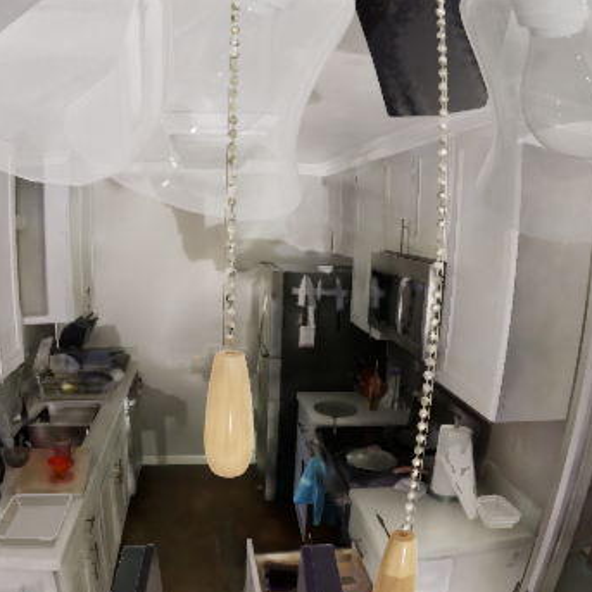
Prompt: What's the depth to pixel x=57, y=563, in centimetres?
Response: approx. 142 cm

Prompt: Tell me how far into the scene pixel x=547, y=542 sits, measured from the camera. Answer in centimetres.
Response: approx. 126 cm

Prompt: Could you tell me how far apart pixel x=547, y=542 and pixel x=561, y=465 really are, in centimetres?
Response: approx. 47 cm

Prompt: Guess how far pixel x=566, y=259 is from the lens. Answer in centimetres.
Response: approx. 159 cm

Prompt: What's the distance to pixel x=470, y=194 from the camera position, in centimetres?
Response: approx. 183 cm

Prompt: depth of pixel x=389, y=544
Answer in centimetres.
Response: approx. 17 cm

